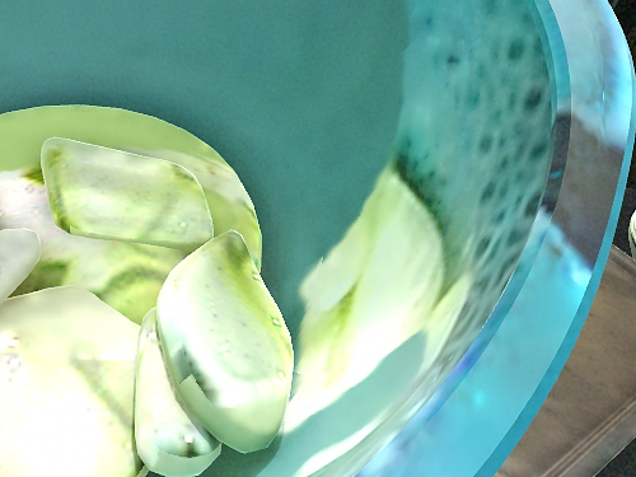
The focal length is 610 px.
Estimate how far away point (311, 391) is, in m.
0.165
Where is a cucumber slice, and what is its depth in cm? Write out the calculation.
Location: (75, 193)
Endpoints: (44, 181), (210, 215)
Span in pixels = √((210 - 44)² + (215 - 181)²) = 169 px
True span ≈ 5.6 cm
Depth = focal length · true span / span in pixels = 610 · 5.6 / 169 = 20.2 cm
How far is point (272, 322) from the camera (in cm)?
17.2
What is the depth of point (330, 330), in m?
0.183
